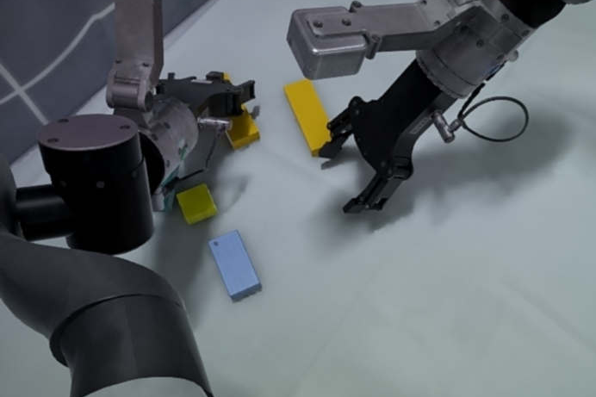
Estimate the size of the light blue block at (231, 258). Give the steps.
Actual size: about 6.2 cm
Opposite edges: (222, 236), (247, 294)
Size in pixels = sqrt((247 - 222)^2 + (294 - 236)^2) = 63 px
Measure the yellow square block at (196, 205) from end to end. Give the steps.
Actual size: about 3.3 cm
Opposite edges: (190, 188), (202, 219)
Size in pixels = sqrt((202 - 190)^2 + (219 - 188)^2) = 33 px
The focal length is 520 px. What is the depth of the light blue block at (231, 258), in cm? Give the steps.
Depth = focal length * actual size / size in pixels = 520 * 6.2 / 63 = 51.2 cm
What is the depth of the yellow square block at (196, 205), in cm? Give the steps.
Depth = focal length * actual size / size in pixels = 520 * 3.3 / 33 = 52.0 cm
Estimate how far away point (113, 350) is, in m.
0.232
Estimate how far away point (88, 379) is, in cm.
22.7
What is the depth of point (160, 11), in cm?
37.1
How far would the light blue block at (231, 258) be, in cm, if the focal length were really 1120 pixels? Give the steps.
Depth = focal length * actual size / size in pixels = 1120 * 6.2 / 63 = 110.2 cm
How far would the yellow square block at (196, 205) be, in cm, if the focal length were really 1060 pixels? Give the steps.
Depth = focal length * actual size / size in pixels = 1060 * 3.3 / 33 = 106.0 cm
